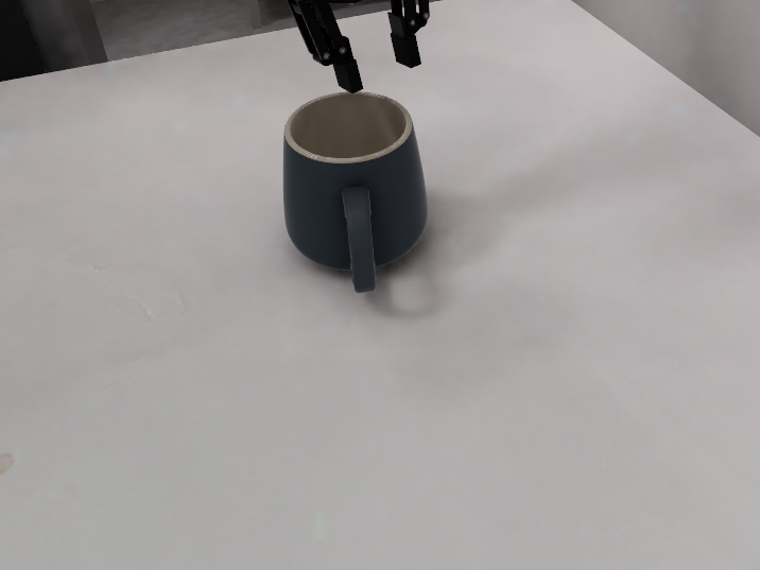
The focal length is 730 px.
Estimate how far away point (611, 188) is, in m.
0.528
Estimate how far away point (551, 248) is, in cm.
47.7
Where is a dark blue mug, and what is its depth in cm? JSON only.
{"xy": [360, 149], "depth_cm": 50.1}
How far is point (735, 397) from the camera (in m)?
0.388
